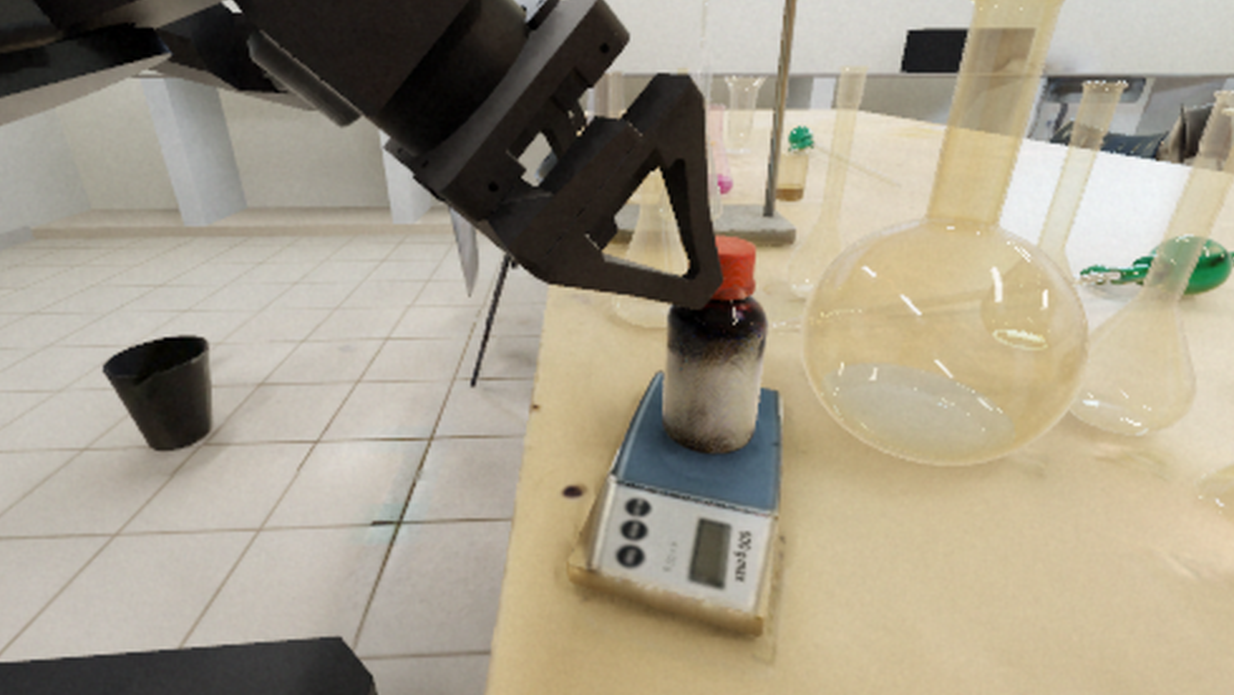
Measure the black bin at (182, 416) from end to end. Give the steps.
True span ≈ 31.6 cm
Edges: (153, 340), (169, 450)
Span in pixels = √((169 − 153)² + (450 − 340)²) = 111 px
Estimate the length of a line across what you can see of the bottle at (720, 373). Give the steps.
True span ≈ 4.3 cm
Edges: (665, 371), (759, 376)
Span in pixels = √((759 − 665)² + (376 − 371)²) = 94 px
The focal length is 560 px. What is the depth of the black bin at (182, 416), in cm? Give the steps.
Depth = focal length × true span / span in pixels = 560 × 31.6 / 111 = 159.4 cm
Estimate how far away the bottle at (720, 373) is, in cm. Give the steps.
Depth = focal length × true span / span in pixels = 560 × 4.3 / 94 = 25.6 cm
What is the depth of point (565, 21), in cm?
14.4
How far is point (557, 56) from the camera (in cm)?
13.7
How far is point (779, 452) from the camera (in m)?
0.27
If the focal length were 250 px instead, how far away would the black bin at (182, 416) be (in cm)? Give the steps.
Depth = focal length × true span / span in pixels = 250 × 31.6 / 111 = 71.2 cm
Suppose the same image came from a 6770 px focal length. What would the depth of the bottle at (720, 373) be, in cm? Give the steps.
Depth = focal length × true span / span in pixels = 6770 × 4.3 / 94 = 309.7 cm
